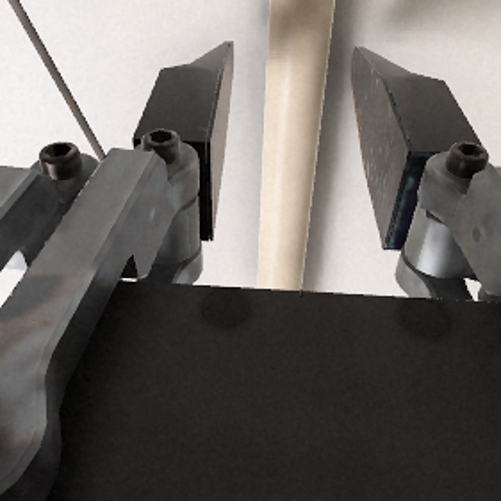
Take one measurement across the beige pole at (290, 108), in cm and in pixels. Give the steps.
True size ≈ 1.6 cm
Edges: (264, 108), (322, 110)
Size in the image = sqrt((322 - 264)^2 + (110 - 108)^2) = 58 px
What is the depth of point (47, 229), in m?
0.061
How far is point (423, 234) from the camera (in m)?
0.076
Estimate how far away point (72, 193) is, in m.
0.066
